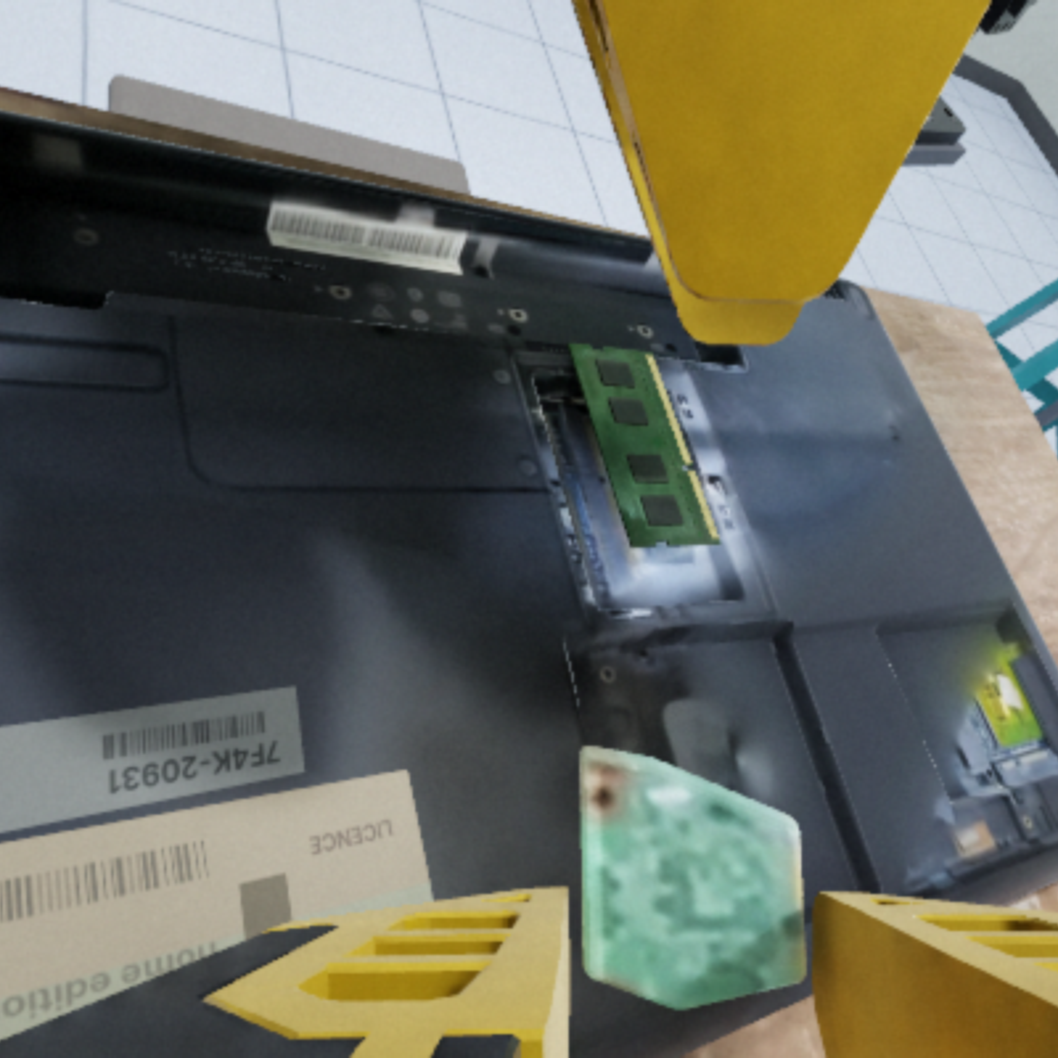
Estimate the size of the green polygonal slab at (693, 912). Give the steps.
Physical size ≈ 2.7 cm
Endpoints: (691, 775), (695, 1007)
Size in the image = √((695 - 691)² + (1007 - 775)²) = 232 px
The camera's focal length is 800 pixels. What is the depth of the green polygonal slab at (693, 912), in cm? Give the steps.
Depth = focal length × physical size / size in the image = 800 × 2.7 / 232 = 9.3 cm
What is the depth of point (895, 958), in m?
0.07
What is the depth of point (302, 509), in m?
0.17
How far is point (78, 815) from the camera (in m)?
0.13
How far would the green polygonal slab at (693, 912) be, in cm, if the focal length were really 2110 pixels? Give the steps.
Depth = focal length × physical size / size in the image = 2110 × 2.7 / 232 = 24.6 cm
